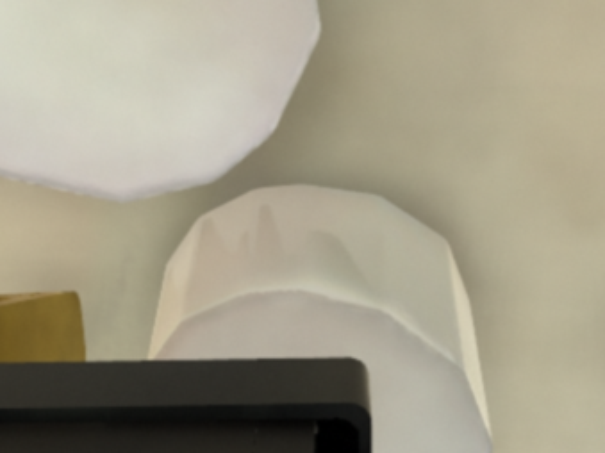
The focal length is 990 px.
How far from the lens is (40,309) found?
0.154 meters

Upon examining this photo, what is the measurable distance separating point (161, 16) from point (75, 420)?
61 mm

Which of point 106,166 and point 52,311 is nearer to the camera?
point 106,166

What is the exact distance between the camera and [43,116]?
13.6 centimetres

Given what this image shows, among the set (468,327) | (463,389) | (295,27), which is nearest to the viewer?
(295,27)

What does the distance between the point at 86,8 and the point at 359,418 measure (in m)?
0.070

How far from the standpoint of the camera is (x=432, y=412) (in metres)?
0.159

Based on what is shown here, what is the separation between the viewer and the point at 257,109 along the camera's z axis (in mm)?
135

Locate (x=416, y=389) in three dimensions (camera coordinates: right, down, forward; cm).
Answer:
(1.8, 2.6, 15.7)

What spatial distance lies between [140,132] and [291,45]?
24mm

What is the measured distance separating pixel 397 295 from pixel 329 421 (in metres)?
0.066

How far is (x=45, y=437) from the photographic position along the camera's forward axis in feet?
0.279

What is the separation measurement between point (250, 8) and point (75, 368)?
57 mm

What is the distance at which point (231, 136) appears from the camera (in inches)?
5.40

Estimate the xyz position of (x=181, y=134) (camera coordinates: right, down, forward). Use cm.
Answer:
(-1.7, -1.3, 13.7)

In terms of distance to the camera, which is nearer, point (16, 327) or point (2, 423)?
point (2, 423)

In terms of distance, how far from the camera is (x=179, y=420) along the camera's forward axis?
87mm

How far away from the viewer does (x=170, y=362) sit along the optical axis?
0.306 feet

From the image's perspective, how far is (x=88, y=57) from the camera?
0.434ft

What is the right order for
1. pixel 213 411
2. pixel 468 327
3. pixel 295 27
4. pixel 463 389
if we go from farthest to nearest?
pixel 468 327, pixel 463 389, pixel 295 27, pixel 213 411

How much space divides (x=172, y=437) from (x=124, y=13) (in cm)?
6.5

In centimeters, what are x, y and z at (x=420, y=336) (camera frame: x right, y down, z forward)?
(1.8, 1.7, 15.4)

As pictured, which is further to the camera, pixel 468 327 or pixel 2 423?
pixel 468 327
